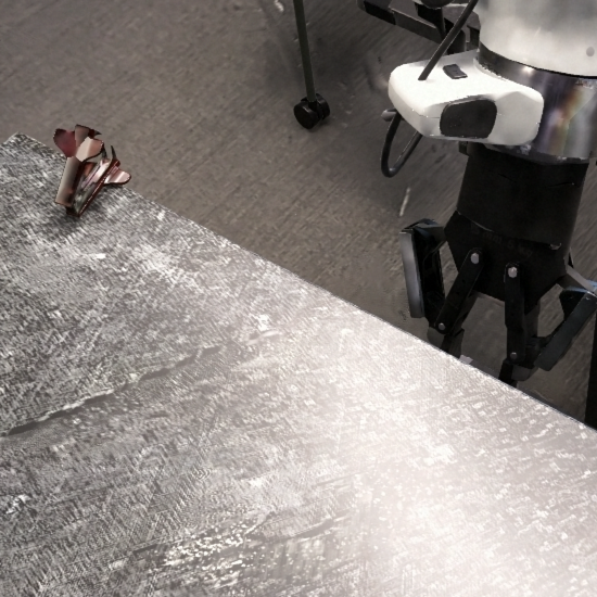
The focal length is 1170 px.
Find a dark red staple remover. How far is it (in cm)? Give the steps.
Location: (85, 147)
Endpoints: (54, 134), (97, 193)
Apparent span = sqrt((97 - 54)**2 + (193 - 134)**2) = 73 px
Actual span ~ 4.6 cm
Depth = focal length * actual span / apparent span = 1170 * 4.6 / 73 = 73.7 cm
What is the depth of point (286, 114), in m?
2.129
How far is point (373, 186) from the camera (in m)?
2.012
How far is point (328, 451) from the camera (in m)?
0.656
